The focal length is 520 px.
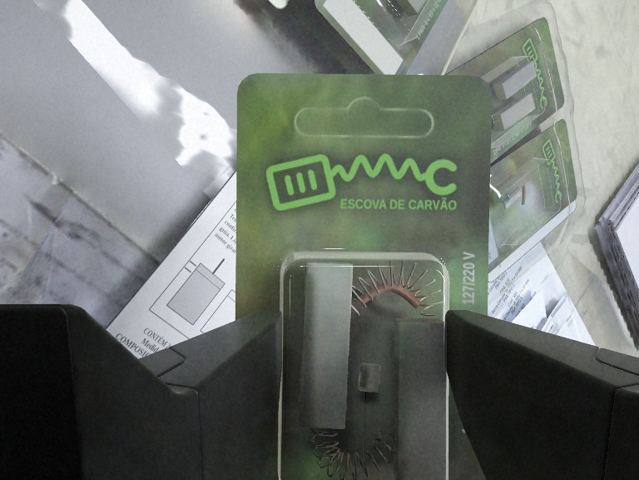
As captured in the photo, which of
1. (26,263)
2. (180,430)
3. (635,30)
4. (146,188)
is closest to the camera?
(180,430)

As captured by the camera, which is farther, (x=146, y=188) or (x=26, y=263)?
(x=146, y=188)

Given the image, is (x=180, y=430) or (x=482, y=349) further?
(x=482, y=349)

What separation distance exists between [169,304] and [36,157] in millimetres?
68

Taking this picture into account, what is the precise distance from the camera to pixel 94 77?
0.186 m

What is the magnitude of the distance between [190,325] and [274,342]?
4.82 inches

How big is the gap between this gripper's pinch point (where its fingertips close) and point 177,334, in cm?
11.3

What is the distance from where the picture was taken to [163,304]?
0.194 metres

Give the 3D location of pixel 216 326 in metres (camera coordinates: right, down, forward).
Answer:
(-0.041, 0.034, 0.207)

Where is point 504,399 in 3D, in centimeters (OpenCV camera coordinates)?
(2.7, 2.3, 7.5)

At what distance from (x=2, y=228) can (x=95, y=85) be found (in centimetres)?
5.9

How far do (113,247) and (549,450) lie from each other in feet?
0.555

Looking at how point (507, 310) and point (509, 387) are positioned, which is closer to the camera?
point (509, 387)

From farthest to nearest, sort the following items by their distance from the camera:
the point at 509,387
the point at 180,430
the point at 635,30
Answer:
the point at 635,30, the point at 509,387, the point at 180,430

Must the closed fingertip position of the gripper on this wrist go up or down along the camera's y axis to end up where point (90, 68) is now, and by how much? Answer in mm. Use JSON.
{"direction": "up", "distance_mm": 80}

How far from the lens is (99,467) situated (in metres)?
0.035

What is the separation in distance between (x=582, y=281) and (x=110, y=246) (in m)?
0.335

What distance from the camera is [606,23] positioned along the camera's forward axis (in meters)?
0.370

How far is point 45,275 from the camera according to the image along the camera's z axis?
183 mm

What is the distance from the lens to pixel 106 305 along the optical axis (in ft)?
0.641

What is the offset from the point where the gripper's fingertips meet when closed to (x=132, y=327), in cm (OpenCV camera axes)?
(-7.4, 1.2, 8.4)

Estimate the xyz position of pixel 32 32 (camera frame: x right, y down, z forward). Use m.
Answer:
(-0.095, -0.069, 0.174)

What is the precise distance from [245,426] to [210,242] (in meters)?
0.138

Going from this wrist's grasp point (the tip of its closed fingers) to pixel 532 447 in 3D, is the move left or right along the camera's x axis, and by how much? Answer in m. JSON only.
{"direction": "right", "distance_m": 0.021}

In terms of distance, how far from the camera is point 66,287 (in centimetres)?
18.7

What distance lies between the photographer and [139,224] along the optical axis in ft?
0.654

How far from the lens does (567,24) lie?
34.5cm
